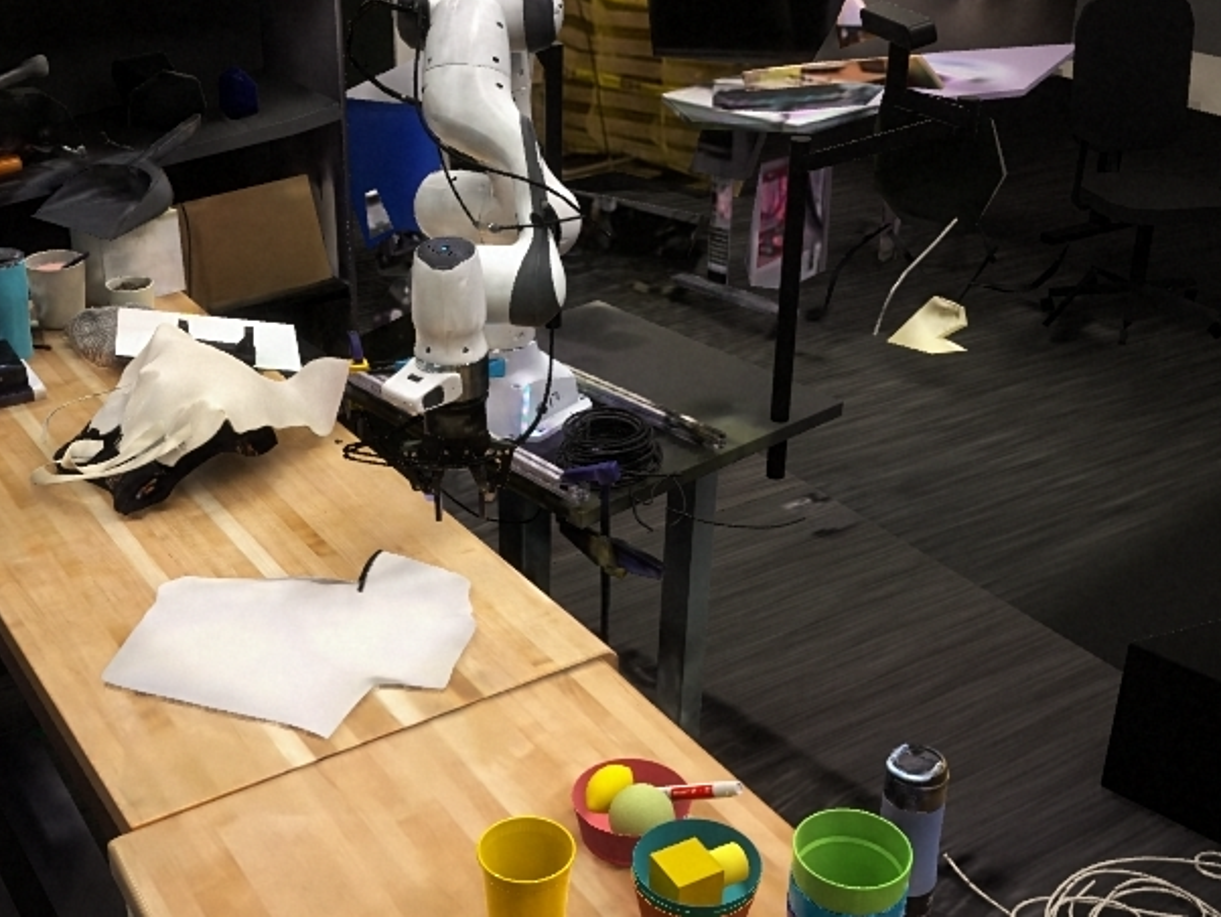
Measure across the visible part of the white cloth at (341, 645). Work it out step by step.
Actual span ~ 43.3 cm
Edges: (101, 678), (474, 627)
Span in the image = sqrt((474 - 101)**2 + (678 - 627)**2) = 376 px
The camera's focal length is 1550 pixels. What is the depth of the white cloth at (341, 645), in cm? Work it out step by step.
Distance = focal length * actual span / span in the image = 1550 * 43.3 / 376 = 178.5 cm
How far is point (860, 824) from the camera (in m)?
1.20
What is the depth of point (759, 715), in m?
3.43
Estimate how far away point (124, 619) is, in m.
1.89
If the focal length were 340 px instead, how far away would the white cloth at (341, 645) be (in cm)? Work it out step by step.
Distance = focal length * actual span / span in the image = 340 * 43.3 / 376 = 39.2 cm
